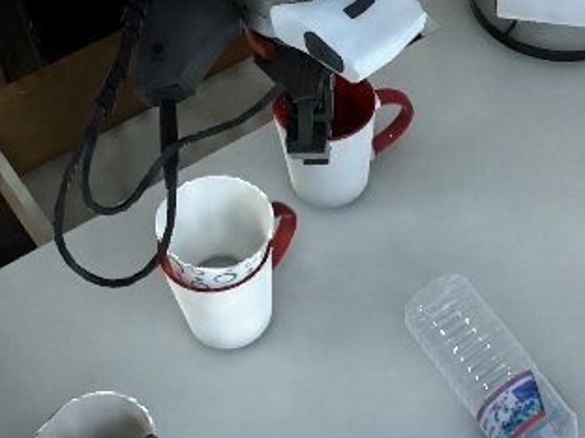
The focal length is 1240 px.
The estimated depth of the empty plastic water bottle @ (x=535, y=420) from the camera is 94.1 cm.
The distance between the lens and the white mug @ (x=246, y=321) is 103.1 cm.
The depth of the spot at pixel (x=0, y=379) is 106.7 cm.
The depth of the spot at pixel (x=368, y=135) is 107.5 cm.
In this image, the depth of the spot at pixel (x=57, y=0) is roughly 216.1 cm.
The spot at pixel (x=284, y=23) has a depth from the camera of 76.4 cm.
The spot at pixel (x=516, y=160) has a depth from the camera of 115.7 cm.
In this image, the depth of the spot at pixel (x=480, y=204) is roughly 113.2 cm.
